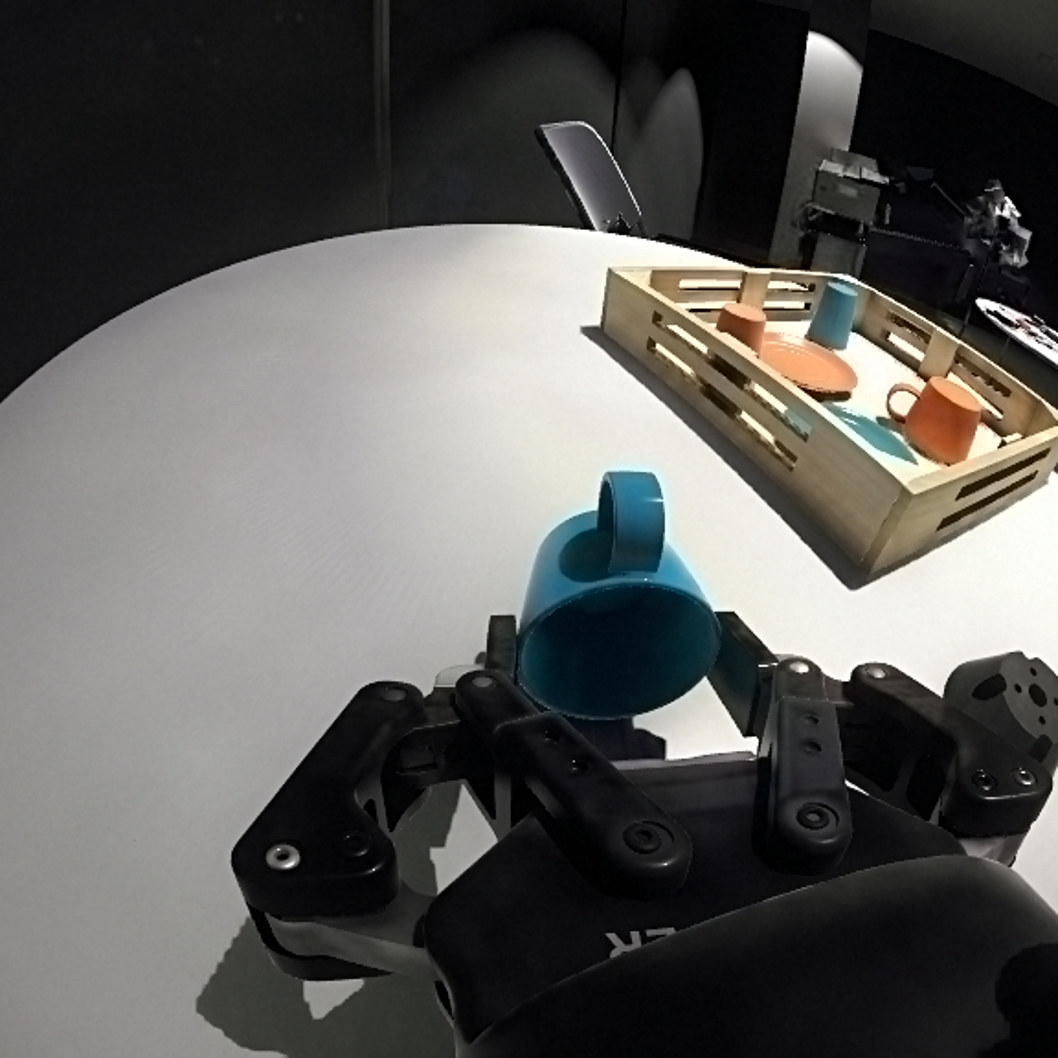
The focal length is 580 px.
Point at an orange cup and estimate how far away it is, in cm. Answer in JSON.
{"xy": [952, 425], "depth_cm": 30.4}
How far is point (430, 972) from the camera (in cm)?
6.3
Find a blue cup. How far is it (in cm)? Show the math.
Position in the image: (640, 632)
Endpoints: (563, 522), (645, 712)
Apparent span = sqrt((645 - 563)^2 + (712 - 522)^2) = 207 px
Real span: about 6.5 cm
Distance from the camera = focal length * real span / apparent span = 580 * 6.5 / 207 = 18.2 cm
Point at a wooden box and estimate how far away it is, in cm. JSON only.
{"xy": [638, 300], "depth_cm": 37.1}
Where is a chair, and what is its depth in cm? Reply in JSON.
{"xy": [610, 204], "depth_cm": 94.4}
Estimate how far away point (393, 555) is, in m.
0.241
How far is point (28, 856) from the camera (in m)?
0.126
